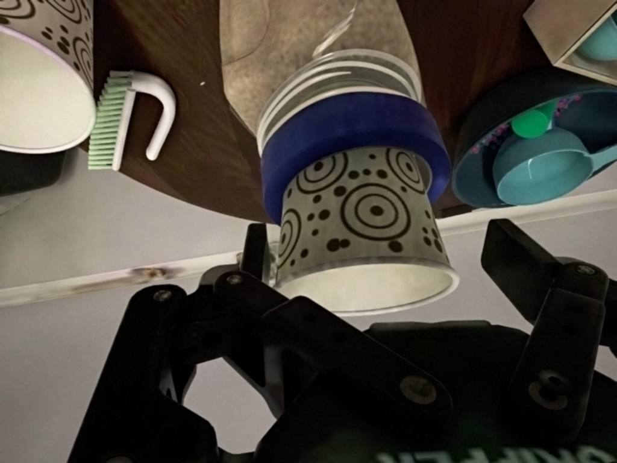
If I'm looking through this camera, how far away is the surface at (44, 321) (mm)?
around 1099 mm
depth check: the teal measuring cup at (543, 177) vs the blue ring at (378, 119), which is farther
the teal measuring cup
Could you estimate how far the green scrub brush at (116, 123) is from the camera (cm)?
around 34.5 cm
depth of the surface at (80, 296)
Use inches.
around 44.2 in
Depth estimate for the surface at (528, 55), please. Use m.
around 0.366 m
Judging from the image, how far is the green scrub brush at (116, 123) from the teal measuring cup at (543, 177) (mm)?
around 449 mm
